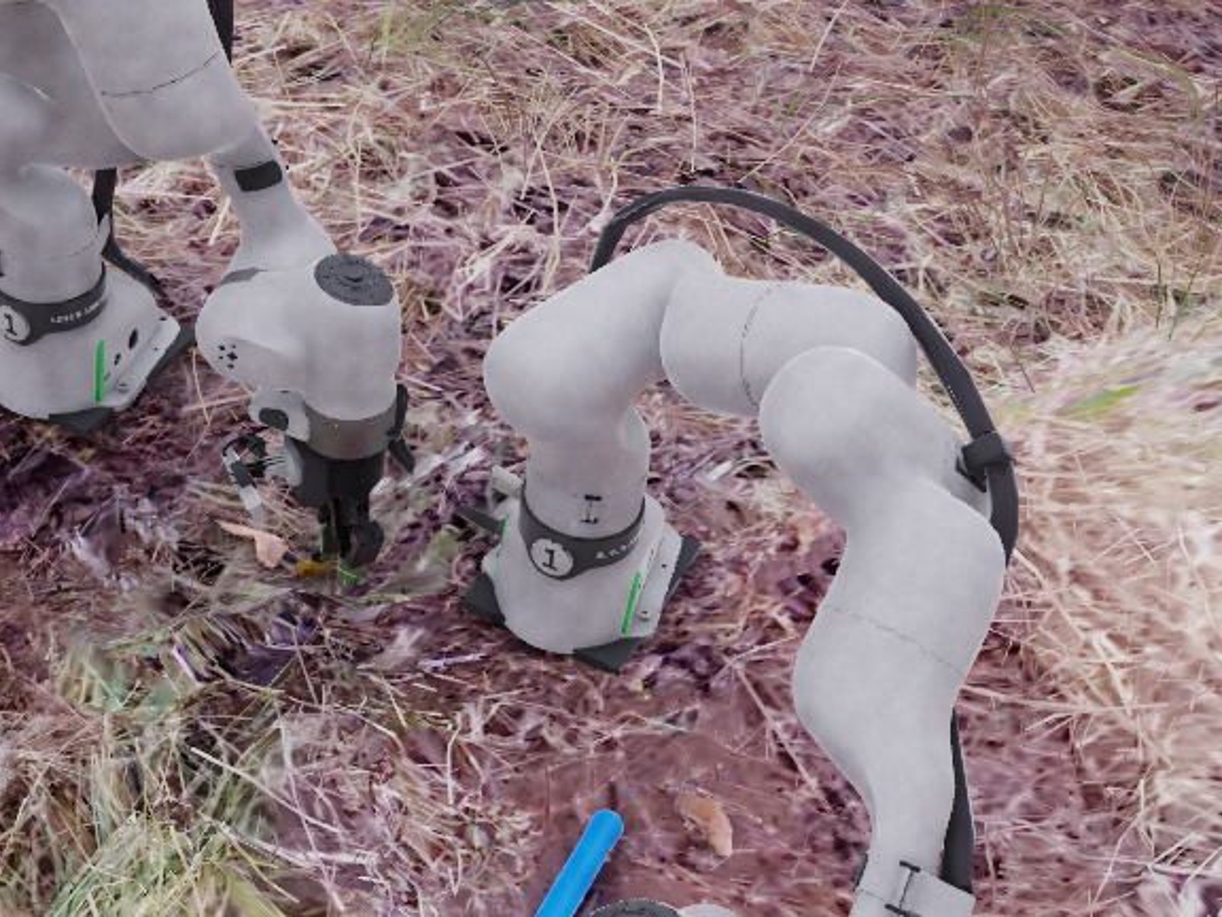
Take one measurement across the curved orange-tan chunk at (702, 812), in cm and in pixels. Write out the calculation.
Physical size ≈ 6.1 cm
Endpoints: (684, 793), (731, 844)
Size in the image = sqrt((731 - 684)^2 + (844 - 793)^2) = 69 px
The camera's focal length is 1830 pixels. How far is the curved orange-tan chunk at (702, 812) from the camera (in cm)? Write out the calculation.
Depth = focal length * physical size / size in the image = 1830 * 6.1 / 69 = 161.8 cm
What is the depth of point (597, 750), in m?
1.68
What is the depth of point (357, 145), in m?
2.34
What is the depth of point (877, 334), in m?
1.36
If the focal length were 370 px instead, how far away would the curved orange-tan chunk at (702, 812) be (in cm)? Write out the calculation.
Depth = focal length * physical size / size in the image = 370 * 6.1 / 69 = 32.7 cm
